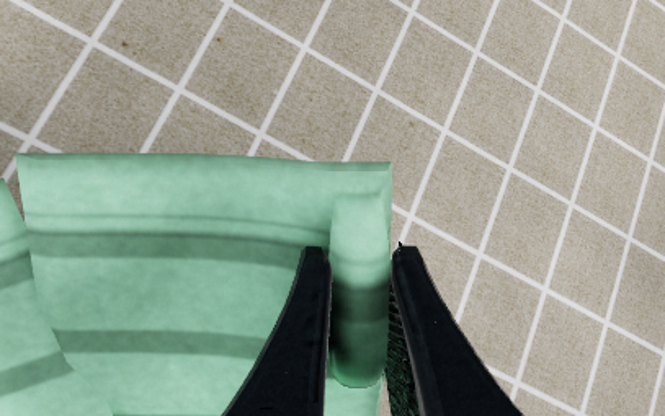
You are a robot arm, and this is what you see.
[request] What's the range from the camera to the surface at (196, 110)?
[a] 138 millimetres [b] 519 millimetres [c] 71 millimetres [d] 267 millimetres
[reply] [d]
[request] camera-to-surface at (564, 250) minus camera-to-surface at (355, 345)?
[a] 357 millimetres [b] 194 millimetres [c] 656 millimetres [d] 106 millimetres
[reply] [b]
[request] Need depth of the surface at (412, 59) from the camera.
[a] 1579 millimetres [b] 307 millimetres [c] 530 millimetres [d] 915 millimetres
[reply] [b]
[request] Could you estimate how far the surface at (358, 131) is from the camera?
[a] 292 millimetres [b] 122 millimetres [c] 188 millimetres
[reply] [a]
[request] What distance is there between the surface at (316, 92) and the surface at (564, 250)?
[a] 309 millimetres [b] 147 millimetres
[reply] [b]
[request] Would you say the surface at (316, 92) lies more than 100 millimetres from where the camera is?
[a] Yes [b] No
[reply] [a]
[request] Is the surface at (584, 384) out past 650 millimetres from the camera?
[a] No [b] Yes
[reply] [a]
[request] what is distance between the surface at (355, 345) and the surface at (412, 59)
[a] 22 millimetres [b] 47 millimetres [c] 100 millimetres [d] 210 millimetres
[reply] [d]
